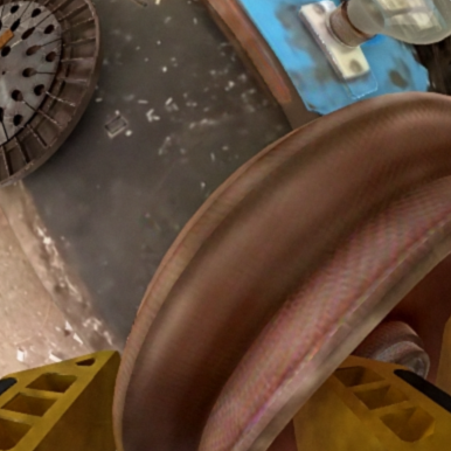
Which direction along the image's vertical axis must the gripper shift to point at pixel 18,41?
Up
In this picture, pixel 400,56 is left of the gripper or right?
Right
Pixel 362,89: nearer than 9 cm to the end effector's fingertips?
No
